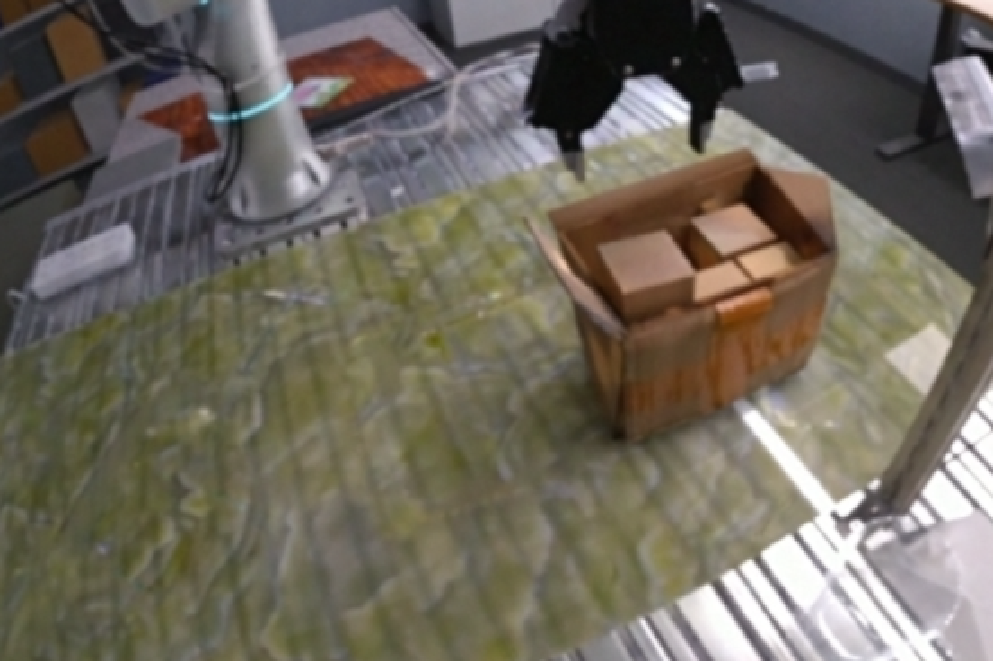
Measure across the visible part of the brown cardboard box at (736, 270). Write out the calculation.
True size ≈ 24.0 cm
Opposite edges: (578, 328), (836, 234)
Apparent size = √((836 − 578)² + (328 − 234)²) = 275 px
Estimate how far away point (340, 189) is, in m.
0.860
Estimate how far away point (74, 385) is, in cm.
62.5
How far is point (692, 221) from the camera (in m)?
0.575
